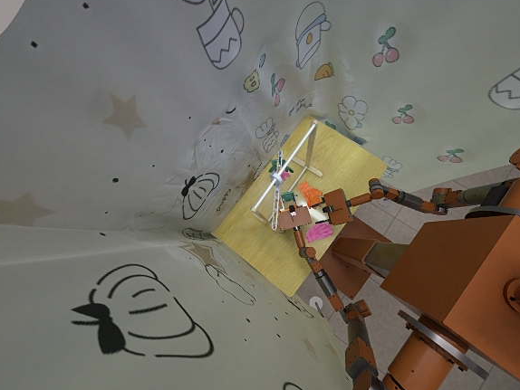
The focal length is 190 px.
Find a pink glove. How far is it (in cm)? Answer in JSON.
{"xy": [323, 231], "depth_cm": 110.6}
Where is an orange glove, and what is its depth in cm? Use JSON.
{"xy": [305, 188], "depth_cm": 116.7}
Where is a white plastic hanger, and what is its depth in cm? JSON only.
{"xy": [279, 167], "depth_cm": 88.0}
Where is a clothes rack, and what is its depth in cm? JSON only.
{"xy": [311, 138], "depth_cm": 86.0}
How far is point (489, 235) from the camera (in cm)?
40.5
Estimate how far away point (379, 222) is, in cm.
178.6
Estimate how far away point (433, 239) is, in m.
0.547
